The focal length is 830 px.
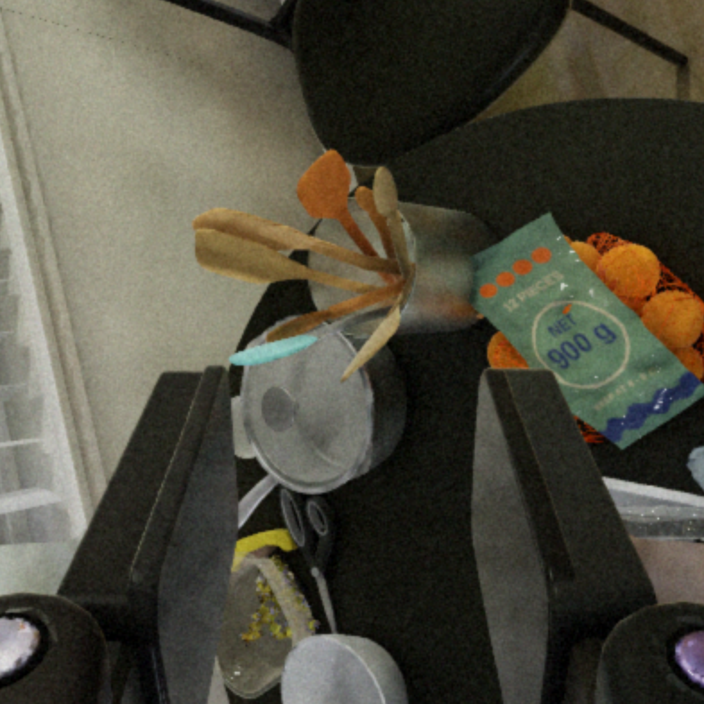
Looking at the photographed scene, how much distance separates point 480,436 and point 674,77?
5.109 ft

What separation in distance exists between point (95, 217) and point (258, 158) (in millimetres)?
456

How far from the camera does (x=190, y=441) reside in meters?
0.071

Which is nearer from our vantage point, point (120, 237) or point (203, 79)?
point (120, 237)

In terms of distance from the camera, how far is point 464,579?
91.7 centimetres

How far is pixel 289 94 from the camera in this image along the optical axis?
1.855 meters

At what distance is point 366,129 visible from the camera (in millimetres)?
1312

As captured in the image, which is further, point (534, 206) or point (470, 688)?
point (470, 688)

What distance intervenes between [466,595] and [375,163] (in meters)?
0.707

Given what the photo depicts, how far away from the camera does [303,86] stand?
1.399 m

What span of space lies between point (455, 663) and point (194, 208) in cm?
94.4

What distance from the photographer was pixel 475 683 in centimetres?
91.4

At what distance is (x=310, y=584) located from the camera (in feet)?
3.497

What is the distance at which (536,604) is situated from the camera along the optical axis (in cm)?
5.9

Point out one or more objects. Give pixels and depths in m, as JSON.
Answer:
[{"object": "long wooden spoon", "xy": [387, 188], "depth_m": 0.695}, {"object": "turquoise cooking spoon", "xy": [283, 346], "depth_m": 0.764}, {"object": "orange-brown spatula", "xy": [321, 203], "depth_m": 0.766}]

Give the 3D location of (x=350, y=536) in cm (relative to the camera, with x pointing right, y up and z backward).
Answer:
(-0.2, -22.6, -102.0)

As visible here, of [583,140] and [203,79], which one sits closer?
[583,140]

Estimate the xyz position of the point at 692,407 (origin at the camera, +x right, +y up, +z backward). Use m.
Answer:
(0.308, -0.050, -0.753)
